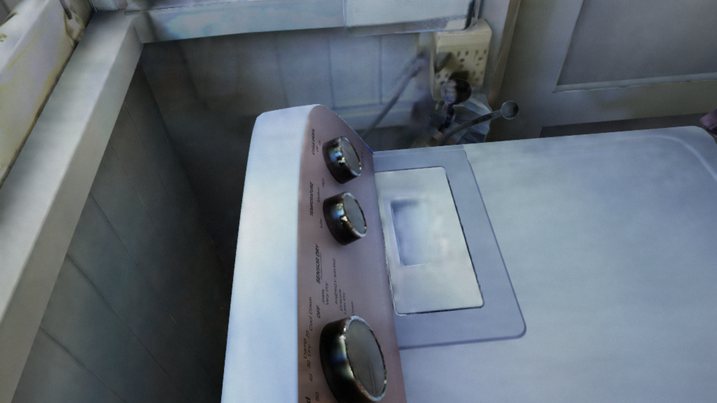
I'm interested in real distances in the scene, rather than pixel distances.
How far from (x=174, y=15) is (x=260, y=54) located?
0.13 metres

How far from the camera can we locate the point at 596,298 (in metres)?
0.55

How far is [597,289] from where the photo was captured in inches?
21.89

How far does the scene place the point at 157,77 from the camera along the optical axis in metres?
0.75

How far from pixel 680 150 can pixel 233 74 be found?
2.206 feet

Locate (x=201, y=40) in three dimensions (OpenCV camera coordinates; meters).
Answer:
(-0.229, -0.234, 0.709)

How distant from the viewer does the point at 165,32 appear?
664mm

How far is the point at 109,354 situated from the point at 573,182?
62.5cm

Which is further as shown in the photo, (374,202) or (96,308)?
(374,202)

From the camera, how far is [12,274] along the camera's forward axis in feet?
1.25

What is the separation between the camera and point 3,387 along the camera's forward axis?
0.35 m

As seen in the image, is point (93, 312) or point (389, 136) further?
point (389, 136)

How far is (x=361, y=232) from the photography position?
1.595 ft

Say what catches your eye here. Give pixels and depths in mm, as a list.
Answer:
- dryer timer dial (350, 361): 356 mm
- dryer knob (344, 171): 531 mm

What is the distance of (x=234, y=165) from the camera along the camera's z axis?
903 mm

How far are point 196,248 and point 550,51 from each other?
2.378 feet

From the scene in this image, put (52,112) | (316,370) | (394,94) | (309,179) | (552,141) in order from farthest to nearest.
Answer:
(394,94)
(552,141)
(52,112)
(309,179)
(316,370)

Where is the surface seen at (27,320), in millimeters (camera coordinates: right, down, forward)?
(-261, 94, 384)
